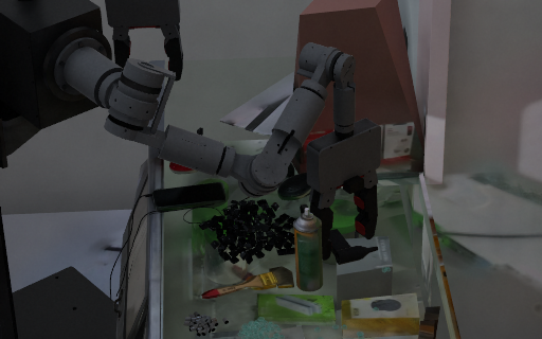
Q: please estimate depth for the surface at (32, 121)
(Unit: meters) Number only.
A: 3.55
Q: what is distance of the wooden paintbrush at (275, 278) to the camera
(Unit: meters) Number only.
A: 3.58
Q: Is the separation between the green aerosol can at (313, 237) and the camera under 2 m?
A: no
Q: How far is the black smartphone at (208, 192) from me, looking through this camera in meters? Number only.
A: 3.86
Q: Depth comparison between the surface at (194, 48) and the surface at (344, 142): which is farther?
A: surface at (194, 48)
